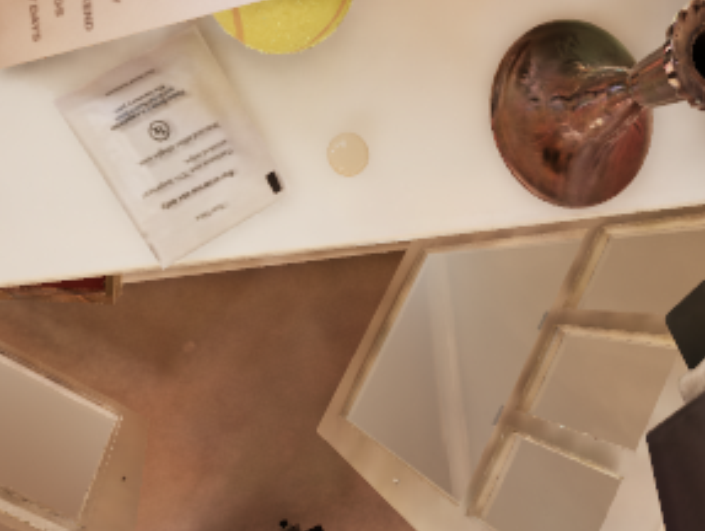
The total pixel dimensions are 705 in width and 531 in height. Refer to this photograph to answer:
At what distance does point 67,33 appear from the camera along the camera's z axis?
23.8cm

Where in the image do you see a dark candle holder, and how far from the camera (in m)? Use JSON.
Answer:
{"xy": [595, 126], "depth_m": 0.296}

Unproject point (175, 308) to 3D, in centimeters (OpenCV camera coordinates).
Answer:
(-36.9, 9.3, 129.9)

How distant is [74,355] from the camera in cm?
124.2

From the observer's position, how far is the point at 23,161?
9.89 inches

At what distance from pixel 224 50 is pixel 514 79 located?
138 mm

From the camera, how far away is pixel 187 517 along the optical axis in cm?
129.6

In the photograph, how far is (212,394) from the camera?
1.316 m

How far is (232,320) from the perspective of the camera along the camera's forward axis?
1332 millimetres

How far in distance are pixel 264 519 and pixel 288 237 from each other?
1.215m

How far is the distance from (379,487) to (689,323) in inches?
30.41

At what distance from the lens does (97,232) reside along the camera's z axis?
0.847 ft

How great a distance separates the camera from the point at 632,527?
49.2cm

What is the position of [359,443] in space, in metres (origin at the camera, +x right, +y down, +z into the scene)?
(0.012, 0.305, 1.051)

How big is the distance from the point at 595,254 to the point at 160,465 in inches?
38.33

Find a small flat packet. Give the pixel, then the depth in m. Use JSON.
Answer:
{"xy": [175, 146], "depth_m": 0.264}
